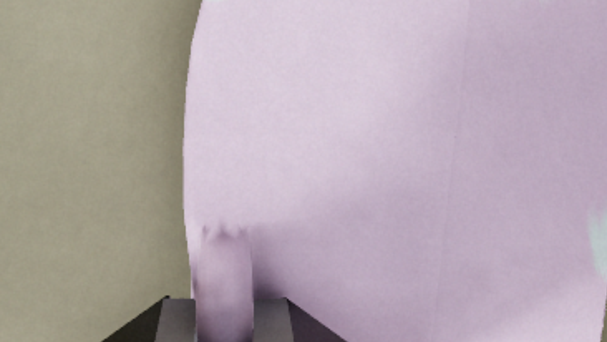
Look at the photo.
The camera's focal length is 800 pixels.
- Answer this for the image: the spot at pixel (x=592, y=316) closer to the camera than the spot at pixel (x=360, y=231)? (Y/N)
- N
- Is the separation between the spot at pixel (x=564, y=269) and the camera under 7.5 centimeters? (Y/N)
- N
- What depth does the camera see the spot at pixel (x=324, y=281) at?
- about 14.1 centimeters
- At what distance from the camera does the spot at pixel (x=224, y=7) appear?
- about 13.1 centimeters
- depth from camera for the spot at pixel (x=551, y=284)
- about 16.2 centimeters
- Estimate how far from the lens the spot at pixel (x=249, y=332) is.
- about 12.4 centimeters
